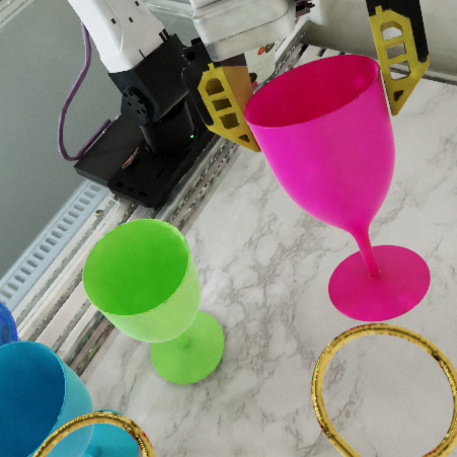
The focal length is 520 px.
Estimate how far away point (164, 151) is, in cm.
64.4
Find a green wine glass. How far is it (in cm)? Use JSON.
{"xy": [158, 275], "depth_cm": 46.6}
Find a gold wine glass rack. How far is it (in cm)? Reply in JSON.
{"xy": [456, 384], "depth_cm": 17.5}
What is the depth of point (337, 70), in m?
0.338
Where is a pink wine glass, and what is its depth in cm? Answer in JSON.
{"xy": [334, 150], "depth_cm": 28.5}
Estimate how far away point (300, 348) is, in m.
0.500
